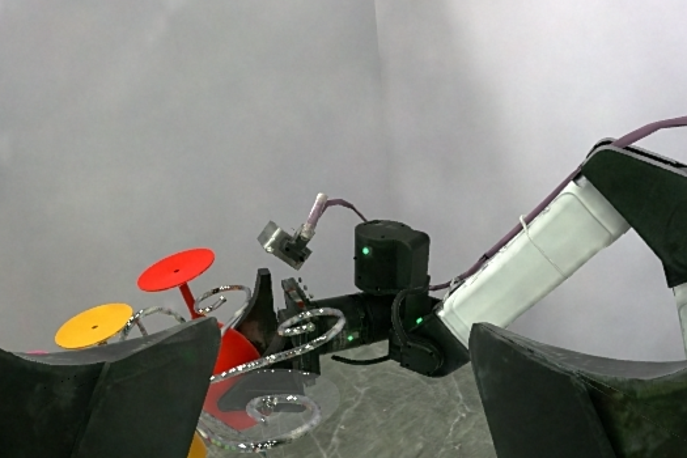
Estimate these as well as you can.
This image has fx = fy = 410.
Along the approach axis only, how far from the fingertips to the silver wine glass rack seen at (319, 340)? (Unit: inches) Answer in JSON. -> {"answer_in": 2.4}
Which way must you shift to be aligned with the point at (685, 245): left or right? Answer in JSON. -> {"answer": "right"}
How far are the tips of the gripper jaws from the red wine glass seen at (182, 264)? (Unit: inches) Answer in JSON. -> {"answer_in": 10.1}
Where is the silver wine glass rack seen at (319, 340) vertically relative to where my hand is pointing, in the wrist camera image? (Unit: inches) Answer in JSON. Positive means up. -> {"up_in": -4.0}
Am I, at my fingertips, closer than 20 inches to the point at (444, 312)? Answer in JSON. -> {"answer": true}
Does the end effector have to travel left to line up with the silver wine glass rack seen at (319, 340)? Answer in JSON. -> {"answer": true}
